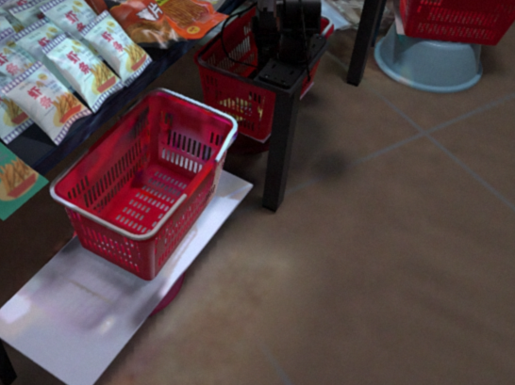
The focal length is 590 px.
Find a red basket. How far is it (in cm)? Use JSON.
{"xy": [92, 224], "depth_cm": 112.7}
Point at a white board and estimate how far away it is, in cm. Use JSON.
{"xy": [84, 289], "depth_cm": 118.9}
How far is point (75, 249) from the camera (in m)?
1.254
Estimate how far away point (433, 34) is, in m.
1.841
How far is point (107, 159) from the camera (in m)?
1.240
